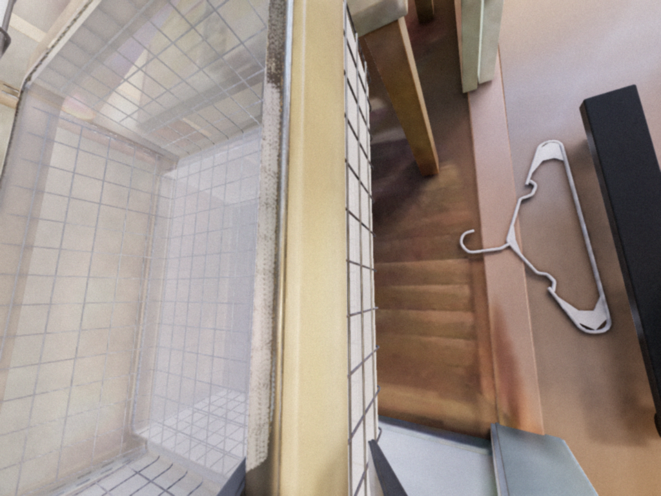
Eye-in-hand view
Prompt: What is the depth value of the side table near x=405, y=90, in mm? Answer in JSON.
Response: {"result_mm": 426}

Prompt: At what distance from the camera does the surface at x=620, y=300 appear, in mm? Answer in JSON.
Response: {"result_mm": 519}

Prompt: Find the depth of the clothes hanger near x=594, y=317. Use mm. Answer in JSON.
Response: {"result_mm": 528}

